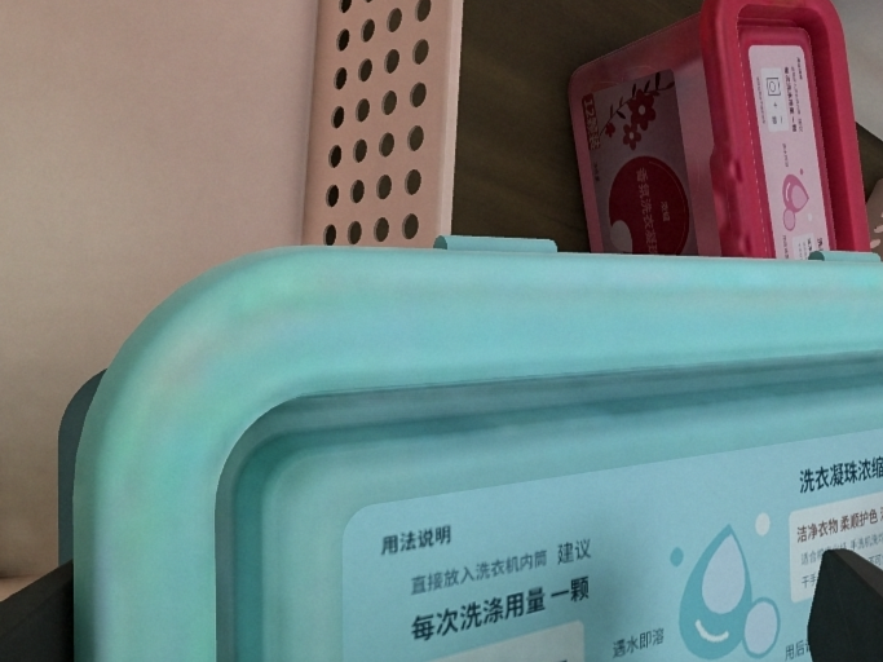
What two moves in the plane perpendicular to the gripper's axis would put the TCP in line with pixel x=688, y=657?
33 mm to the right; 32 mm down.
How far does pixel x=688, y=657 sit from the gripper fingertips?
49 mm.
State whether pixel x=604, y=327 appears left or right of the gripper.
Right.
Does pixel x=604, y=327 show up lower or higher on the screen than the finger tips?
Higher.
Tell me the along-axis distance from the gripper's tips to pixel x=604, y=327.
27 mm.
